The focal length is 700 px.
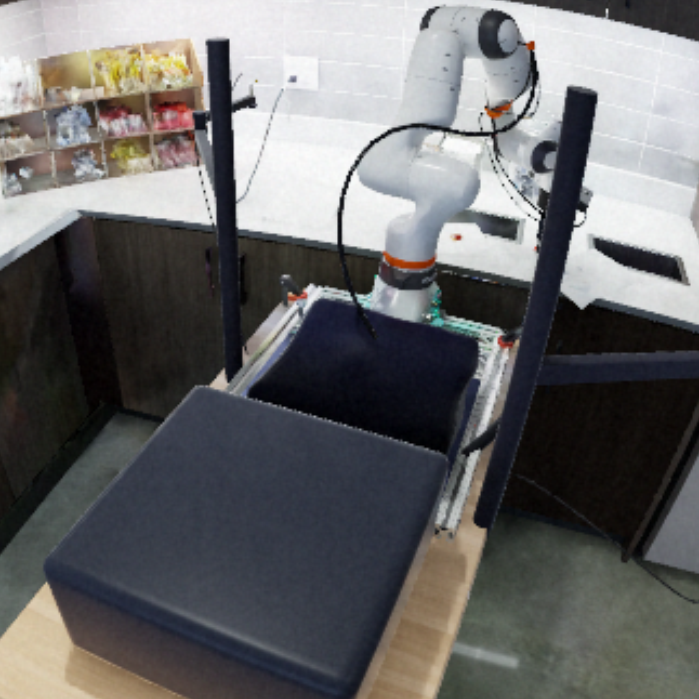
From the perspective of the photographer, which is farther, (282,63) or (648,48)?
(282,63)

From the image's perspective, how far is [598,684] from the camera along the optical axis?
1.688 meters

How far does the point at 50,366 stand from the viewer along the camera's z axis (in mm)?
2023

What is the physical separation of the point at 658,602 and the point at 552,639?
40.3cm

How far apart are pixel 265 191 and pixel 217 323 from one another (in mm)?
416

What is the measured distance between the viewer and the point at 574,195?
80.8cm

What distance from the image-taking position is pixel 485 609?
1.884 metres

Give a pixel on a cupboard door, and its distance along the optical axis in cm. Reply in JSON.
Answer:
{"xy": [1, 323], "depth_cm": 175.0}

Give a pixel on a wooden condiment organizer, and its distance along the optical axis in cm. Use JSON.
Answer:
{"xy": [66, 111], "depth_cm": 199.8}

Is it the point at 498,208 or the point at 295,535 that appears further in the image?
the point at 498,208

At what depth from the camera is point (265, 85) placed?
7.706 feet

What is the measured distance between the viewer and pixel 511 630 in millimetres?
1826

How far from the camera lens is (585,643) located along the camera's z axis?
179.9cm

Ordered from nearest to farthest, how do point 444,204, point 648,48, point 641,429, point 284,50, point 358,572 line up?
point 358,572 → point 444,204 → point 641,429 → point 648,48 → point 284,50

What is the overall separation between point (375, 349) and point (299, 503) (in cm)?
44.6

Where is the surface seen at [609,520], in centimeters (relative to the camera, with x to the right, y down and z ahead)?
(79.9, 49.1, 199.1)

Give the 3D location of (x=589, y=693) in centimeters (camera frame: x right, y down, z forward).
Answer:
(68.0, 89.4, 166.5)

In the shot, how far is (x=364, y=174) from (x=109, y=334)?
1.162 meters

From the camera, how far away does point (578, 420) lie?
1.844m
